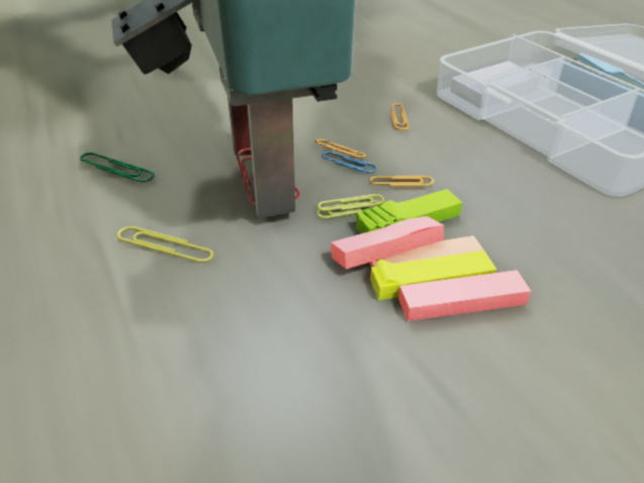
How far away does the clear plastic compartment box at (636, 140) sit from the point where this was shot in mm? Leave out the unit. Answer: 345
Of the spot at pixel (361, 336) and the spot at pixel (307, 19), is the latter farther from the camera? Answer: no
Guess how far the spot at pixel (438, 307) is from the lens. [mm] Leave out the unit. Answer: 236
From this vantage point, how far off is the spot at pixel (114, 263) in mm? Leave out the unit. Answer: 265
